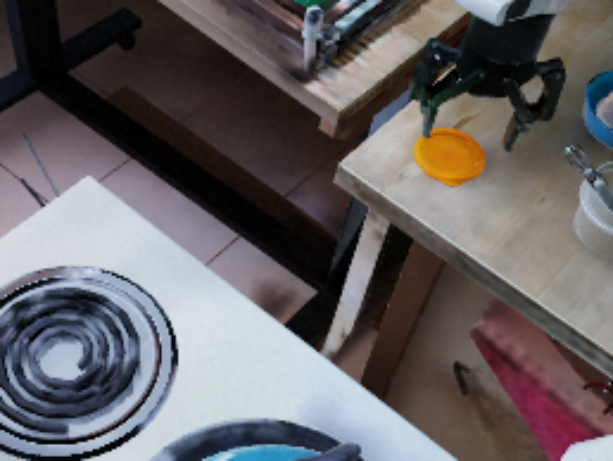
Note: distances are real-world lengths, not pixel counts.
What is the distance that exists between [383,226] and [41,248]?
377mm

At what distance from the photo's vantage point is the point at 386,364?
3.984ft

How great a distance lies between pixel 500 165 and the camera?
3.158 ft

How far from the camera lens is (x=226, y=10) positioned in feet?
3.75

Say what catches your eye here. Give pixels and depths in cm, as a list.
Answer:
- orange round lid (433, 158): 95.2 cm

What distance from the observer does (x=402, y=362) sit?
47.95 inches

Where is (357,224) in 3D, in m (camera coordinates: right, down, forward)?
(0.096, -0.006, 1.597)

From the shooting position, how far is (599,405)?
0.94m

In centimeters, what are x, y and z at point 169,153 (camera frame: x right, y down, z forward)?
(-32.7, -17.7, 198.3)

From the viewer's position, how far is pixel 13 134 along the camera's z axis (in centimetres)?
209.2

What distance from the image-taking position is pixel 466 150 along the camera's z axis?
3.165ft

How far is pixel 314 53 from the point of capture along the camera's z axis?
1.06 m
